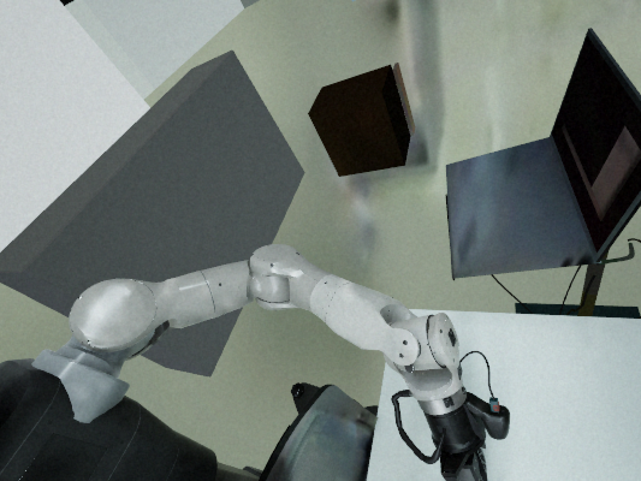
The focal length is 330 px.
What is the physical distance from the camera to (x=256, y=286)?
2.098 feet

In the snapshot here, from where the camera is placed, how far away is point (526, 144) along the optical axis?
0.802 meters

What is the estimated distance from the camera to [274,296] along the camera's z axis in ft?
2.110

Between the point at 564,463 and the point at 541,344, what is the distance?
0.666 ft

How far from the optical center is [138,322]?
1.680 ft

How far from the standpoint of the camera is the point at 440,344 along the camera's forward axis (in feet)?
1.453

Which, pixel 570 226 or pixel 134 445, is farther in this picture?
pixel 570 226

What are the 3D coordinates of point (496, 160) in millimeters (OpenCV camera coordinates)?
(437, -198, 821)

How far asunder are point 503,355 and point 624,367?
0.189 m

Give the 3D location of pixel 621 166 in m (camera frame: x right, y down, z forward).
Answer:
(0.453, -0.111, 0.495)

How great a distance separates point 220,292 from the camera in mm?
597

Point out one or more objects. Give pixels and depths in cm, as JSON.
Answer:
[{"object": "laptop", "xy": [541, 217], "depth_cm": 67.4}]

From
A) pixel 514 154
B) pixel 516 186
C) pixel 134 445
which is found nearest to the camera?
pixel 134 445

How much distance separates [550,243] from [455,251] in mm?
174

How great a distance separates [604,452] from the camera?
1.728ft

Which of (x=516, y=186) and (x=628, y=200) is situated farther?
(x=516, y=186)

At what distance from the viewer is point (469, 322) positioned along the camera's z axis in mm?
748

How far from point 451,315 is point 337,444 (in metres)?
0.378
